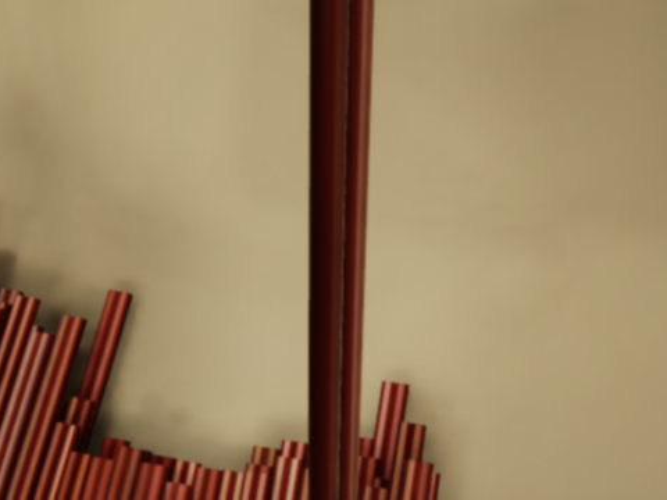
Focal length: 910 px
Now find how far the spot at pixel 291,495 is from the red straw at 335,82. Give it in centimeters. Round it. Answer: Between the red straw at 335,82 and the spot at pixel 291,495, the distance is 13cm.
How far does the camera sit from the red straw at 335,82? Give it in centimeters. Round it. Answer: The camera is separated from the red straw at 335,82 by 7cm.
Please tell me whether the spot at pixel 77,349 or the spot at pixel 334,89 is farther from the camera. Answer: Of the pair the spot at pixel 77,349 and the spot at pixel 334,89, the one farther out is the spot at pixel 77,349.
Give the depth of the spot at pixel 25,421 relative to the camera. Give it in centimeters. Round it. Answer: The range from the camera to the spot at pixel 25,421 is 20cm.
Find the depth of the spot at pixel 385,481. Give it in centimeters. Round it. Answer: In this image, the depth of the spot at pixel 385,481 is roughly 19cm.
